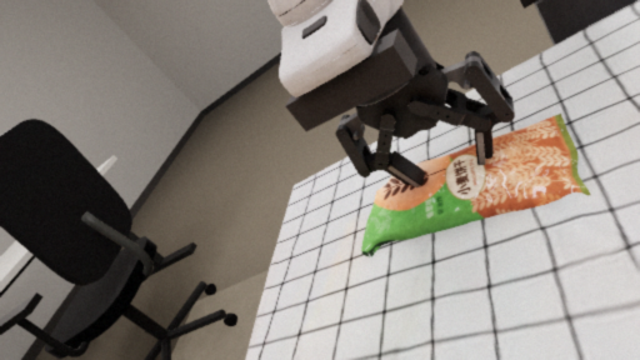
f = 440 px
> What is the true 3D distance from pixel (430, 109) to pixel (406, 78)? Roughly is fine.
9 centimeters
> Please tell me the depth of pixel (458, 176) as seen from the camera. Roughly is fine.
40 centimeters
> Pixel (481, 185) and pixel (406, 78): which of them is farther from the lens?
Pixel (481, 185)
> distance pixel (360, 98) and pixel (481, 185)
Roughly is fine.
15 centimeters
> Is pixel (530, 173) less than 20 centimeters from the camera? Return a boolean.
False
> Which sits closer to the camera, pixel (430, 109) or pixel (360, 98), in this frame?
Pixel (360, 98)
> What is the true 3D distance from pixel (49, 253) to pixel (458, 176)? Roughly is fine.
143 centimeters
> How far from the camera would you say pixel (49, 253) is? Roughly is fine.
141 centimeters
